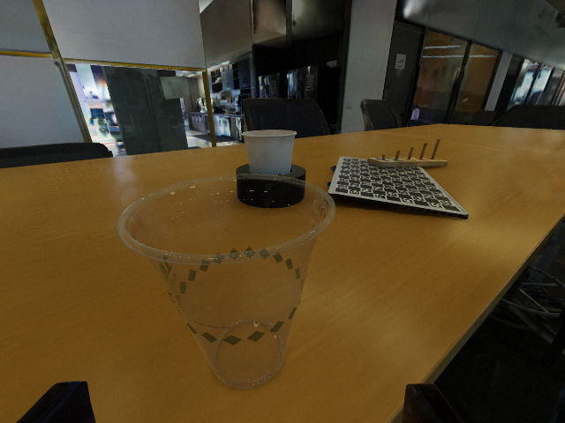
* **closest between the clear cup near column 220, row 285 and the surface at column 536, row 226:** clear cup near column 220, row 285
* **the wooden number peg toy near column 415, row 163 farther than the surface at column 358, row 254 by (cm):** 31.4
* **viewer distance to the surface at column 484, row 221 (cm):** 32.7
* **the checkered board near column 377, row 190 camera depth (cm):** 39.7
